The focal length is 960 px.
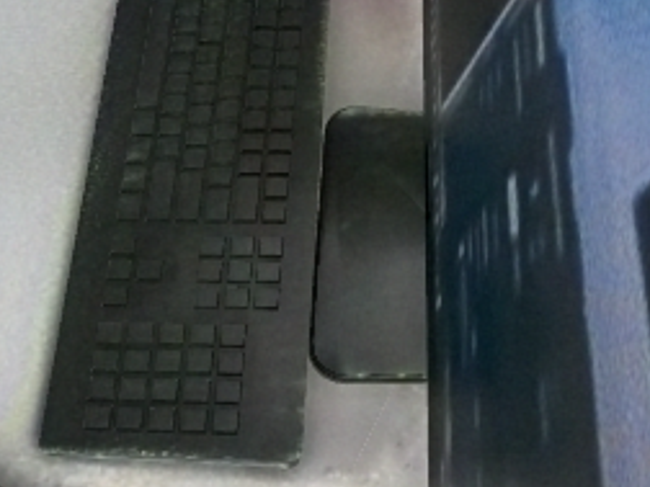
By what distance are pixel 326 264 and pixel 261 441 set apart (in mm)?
125

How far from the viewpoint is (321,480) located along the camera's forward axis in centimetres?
59.6

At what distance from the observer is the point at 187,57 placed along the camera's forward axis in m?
0.705

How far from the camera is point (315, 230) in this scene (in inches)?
26.38

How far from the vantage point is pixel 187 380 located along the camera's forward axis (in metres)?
0.599

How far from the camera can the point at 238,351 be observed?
0.611 m

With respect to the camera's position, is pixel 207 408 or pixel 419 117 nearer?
pixel 207 408

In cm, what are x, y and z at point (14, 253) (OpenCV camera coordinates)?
(-19.9, 0.6, 64.5)

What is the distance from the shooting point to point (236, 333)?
0.613 m

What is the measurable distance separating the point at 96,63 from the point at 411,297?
289mm

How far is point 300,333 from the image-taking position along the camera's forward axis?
0.616m

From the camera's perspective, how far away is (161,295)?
628 millimetres

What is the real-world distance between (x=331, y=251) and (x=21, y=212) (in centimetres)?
20.5

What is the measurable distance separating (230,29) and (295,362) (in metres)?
0.261

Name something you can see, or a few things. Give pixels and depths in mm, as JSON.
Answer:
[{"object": "keyboard", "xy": [225, 173], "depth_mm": 663}]

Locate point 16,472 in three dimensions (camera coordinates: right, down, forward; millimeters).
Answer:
(-177, 132, 585)

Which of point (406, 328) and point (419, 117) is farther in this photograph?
point (419, 117)
